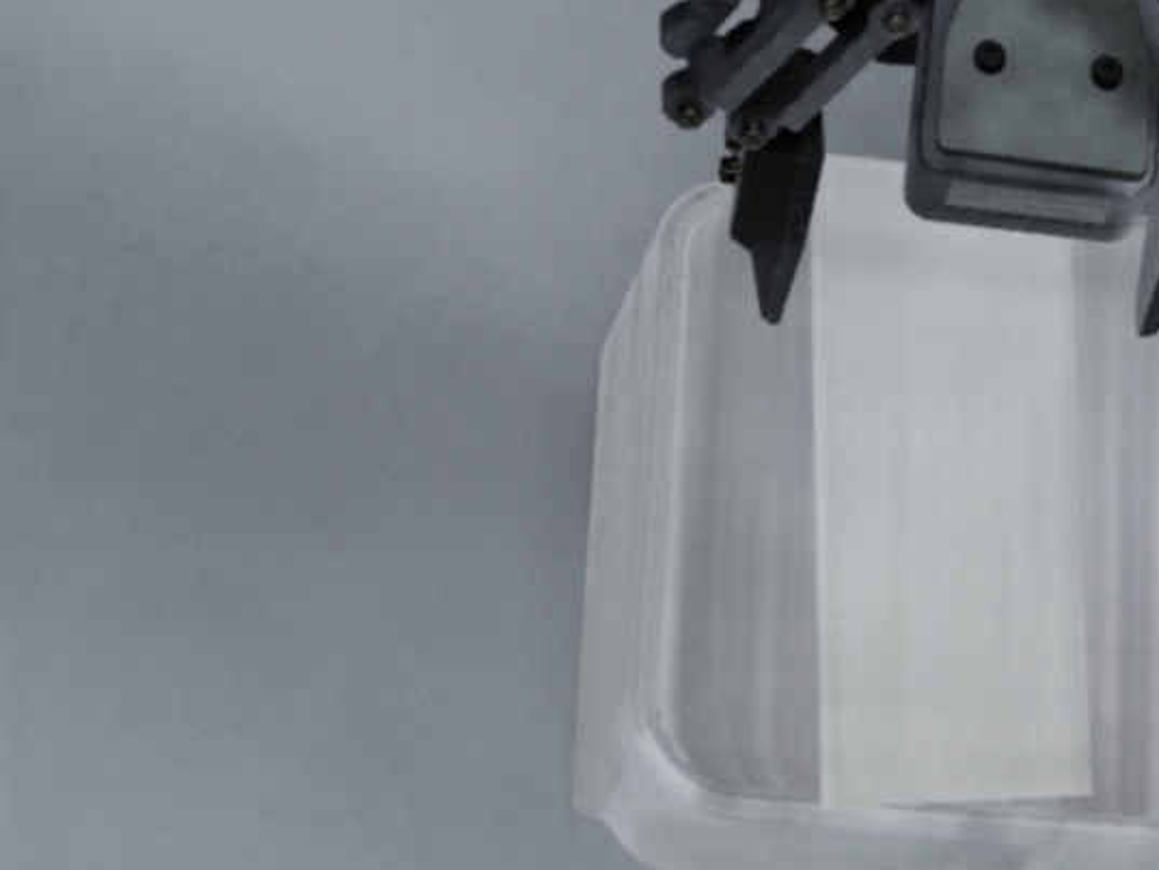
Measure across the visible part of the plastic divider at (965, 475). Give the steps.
Real size ≈ 5.4 cm
Edges: (813, 481), (1080, 472)
Size in the image = √((1080 - 813)² + (481 - 472)²) = 267 px
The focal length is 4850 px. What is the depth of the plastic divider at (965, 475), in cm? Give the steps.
Distance from the camera = focal length × real size / size in the image = 4850 × 5.4 / 267 = 98.1 cm
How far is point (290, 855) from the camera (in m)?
1.02
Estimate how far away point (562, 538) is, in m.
1.05
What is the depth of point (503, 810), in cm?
103.1
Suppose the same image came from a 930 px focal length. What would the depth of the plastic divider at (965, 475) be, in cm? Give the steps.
Distance from the camera = focal length × real size / size in the image = 930 × 5.4 / 267 = 18.8 cm
